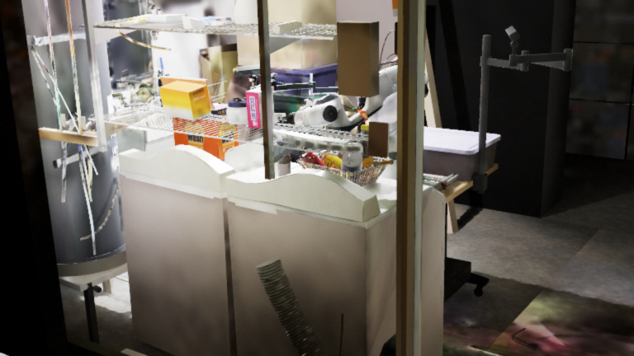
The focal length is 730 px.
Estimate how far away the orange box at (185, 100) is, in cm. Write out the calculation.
Actual size: about 20.7 cm
Edge pixels: (161, 104), (208, 97)
Size in pixels = sqrt((208 - 161)^2 + (104 - 97)^2) = 48 px
Distance = focal length * actual size / size in pixels = 730 * 20.7 / 48 = 314.8 cm
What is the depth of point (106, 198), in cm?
353.6
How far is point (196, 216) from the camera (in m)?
3.170
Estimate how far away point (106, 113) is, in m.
3.478
